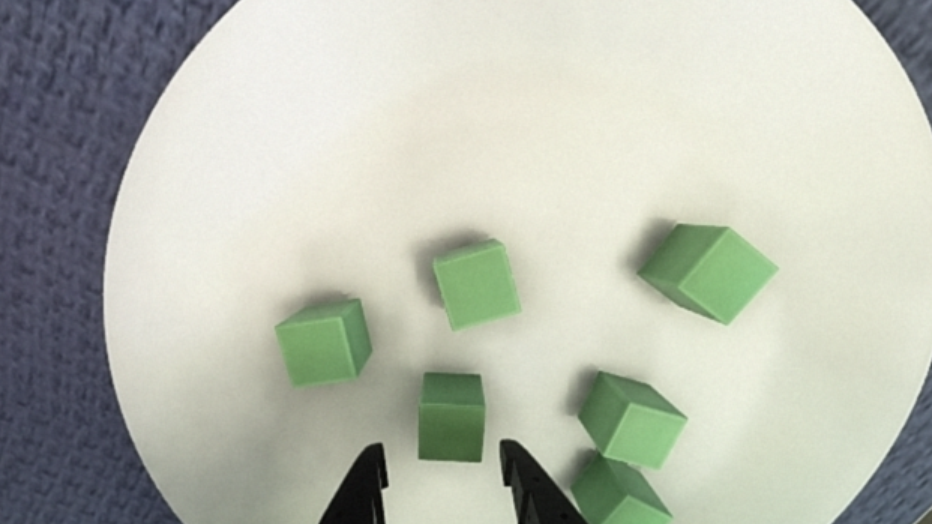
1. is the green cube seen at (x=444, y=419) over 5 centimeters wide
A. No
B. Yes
A. No
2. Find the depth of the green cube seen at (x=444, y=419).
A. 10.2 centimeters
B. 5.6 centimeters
A. 10.2 centimeters
